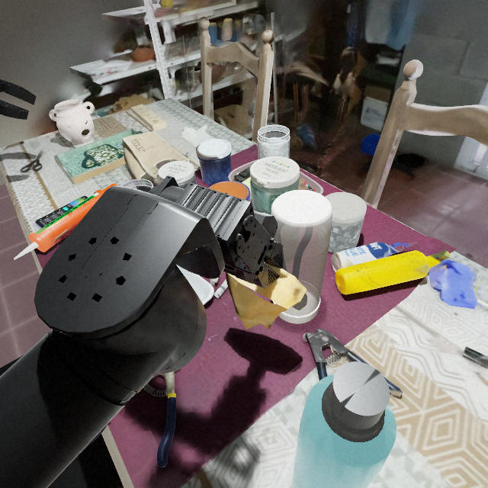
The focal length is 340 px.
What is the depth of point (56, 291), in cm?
19.0
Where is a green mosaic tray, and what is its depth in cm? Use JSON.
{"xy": [83, 162], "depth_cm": 123.4}
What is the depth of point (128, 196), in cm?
21.9
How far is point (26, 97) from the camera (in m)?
0.991
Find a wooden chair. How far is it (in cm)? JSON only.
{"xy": [209, 53], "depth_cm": 143.7}
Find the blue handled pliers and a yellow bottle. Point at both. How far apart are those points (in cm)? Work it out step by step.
Blue handled pliers: pixel (161, 454), depth ~ 51.2 cm
Yellow bottle: pixel (394, 265), depth ~ 70.6 cm
Gap in the image plane ~ 51.9 cm
Depth gap = 70.6 - 51.2 = 19.4 cm
Distance = sqrt(gap in the image plane**2 + depth gap**2) = sqrt(51.9**2 + 19.4**2) = 55.4 cm
